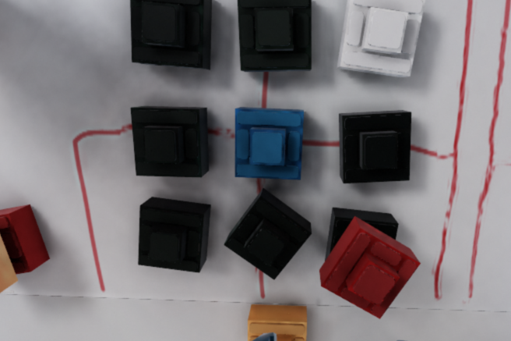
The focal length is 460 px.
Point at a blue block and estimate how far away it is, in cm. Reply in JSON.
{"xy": [269, 134], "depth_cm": 20.3}
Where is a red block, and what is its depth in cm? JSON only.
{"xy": [352, 265], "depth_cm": 19.9}
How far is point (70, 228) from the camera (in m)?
0.25
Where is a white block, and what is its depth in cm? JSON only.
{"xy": [389, 41], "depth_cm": 19.0}
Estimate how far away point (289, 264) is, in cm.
25.5
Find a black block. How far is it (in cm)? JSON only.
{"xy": [269, 239], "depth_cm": 21.8}
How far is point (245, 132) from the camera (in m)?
0.21
